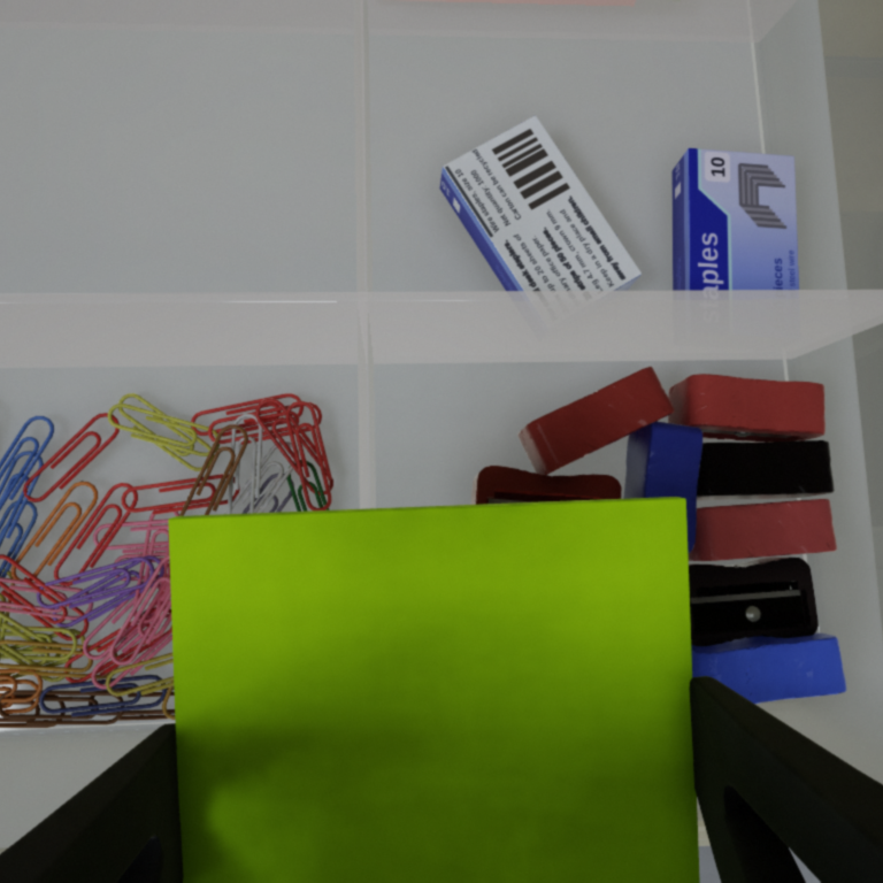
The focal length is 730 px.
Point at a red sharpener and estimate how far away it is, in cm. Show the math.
Pixel: (650, 398)
Edges: (526, 454), (663, 388)
Span in the image = sqrt((663 - 526)^2 + (454 - 388)^2) = 152 px
Actual span: about 3.6 cm
Distance = focal length * actual span / span in the image = 730 * 3.6 / 152 = 17.3 cm
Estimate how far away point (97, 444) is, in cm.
18.1
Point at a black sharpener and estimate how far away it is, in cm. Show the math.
Pixel: (769, 596)
Edges: (748, 561), (755, 636)
Span in the image = sqrt((755 - 748)^2 + (636 - 561)^2) = 75 px
Actual span: about 1.8 cm
Distance = focal length * actual span / span in the image = 730 * 1.8 / 75 = 17.5 cm
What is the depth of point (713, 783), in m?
0.100
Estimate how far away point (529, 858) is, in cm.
10.7
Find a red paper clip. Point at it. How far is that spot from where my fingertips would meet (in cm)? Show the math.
Where the fingertips would meet: at (438, 732), depth: about 11.0 cm
Red paper clip: at (78, 470), depth: about 17.9 cm
Forward = object depth - fingertip depth = 17.9 - 11.0 = 6.9 cm
Right of the fingertips: about -8.8 cm
Down from the fingertips: about -3.7 cm
Total distance = sqrt(forward^2 + right^2 + down^2) = sqrt(6.9^2 + (-8.8)^2 + (-3.7)^2) = 11.8 cm
